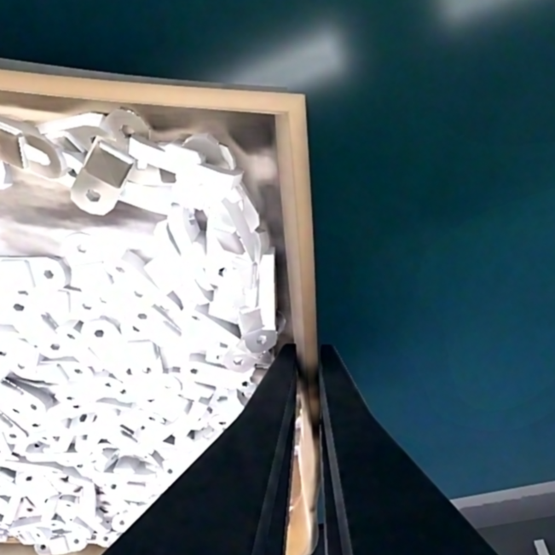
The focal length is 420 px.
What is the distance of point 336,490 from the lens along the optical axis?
63mm

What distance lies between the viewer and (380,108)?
0.449 ft

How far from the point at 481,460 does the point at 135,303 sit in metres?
0.241

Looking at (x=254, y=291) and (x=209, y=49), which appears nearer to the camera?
(x=254, y=291)

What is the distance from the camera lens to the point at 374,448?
0.063m

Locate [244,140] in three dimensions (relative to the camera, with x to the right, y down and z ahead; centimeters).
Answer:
(-0.6, -2.5, 8.0)

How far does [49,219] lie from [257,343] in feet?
0.170

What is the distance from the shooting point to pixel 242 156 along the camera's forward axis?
0.269ft

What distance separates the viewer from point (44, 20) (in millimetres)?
133

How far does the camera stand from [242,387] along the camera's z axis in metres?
0.117

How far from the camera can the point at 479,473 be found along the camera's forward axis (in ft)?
0.845

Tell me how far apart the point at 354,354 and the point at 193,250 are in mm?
134

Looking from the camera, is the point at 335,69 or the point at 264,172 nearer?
the point at 264,172

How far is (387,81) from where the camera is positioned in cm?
13.2

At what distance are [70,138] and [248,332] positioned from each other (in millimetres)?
51

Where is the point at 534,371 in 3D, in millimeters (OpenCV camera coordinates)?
(130, 47, 201)

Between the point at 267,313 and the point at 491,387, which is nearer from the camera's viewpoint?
the point at 267,313
